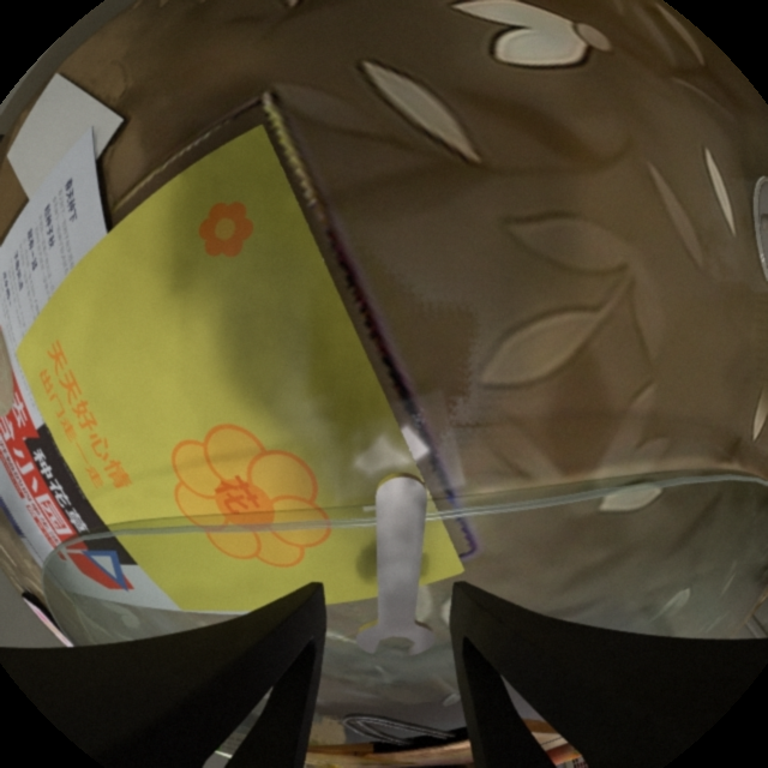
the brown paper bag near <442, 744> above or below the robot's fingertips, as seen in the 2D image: below
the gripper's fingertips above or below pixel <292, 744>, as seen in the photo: above
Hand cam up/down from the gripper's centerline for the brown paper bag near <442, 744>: down
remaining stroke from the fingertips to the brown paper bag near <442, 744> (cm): 5.6
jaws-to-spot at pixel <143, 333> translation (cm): left: 7.3; up: 6.9; forward: 1.1
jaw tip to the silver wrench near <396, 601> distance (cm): 0.9
